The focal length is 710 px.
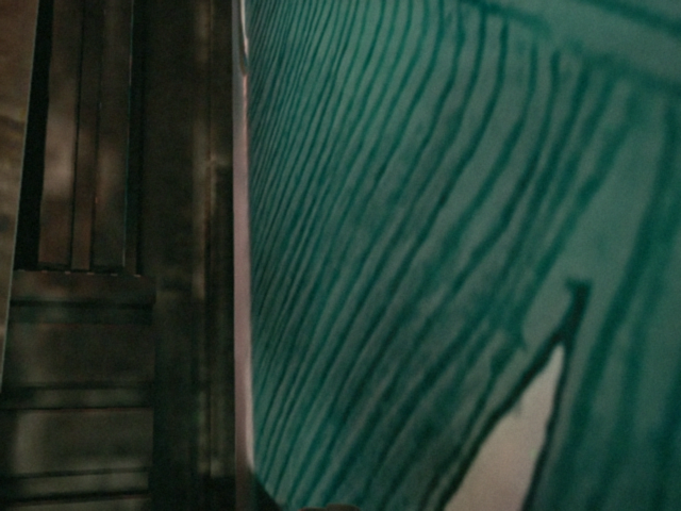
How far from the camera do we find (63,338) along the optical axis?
0.824 ft

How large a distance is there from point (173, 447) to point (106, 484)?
38mm

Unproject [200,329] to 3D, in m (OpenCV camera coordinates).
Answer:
(-0.062, 0.033, 0.312)

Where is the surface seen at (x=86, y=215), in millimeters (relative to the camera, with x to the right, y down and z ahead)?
(-97, -15, 271)

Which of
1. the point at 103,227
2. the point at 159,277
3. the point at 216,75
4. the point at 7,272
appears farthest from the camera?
the point at 216,75

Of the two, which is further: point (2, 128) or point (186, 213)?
point (186, 213)

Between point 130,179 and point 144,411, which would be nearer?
point 144,411

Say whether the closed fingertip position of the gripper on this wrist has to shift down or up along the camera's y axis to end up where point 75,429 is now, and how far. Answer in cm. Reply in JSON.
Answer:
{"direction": "down", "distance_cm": 2.1}

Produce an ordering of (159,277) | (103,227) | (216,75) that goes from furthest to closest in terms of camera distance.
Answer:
(216,75)
(159,277)
(103,227)

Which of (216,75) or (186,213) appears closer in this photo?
(186,213)

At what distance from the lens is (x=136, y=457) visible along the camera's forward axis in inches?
9.88

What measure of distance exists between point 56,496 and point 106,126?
13.7cm

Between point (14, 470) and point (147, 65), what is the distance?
18.2 cm

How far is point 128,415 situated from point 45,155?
0.329ft

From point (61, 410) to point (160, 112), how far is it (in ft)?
0.462

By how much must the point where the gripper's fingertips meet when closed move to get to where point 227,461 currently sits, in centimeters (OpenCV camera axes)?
(-4.4, 4.6, 19.7)

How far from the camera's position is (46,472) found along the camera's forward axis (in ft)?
0.784

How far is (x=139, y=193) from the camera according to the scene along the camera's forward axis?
316mm

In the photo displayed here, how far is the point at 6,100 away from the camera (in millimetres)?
249

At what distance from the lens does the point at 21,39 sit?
0.841 feet

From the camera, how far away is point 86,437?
246 millimetres

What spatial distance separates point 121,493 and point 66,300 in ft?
0.236

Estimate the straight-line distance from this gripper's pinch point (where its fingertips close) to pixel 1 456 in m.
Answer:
0.178

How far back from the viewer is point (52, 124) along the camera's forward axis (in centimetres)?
26.5

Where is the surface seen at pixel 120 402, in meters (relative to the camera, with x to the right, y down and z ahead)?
(-0.081, 0.055, 0.262)

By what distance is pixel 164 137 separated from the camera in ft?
1.043
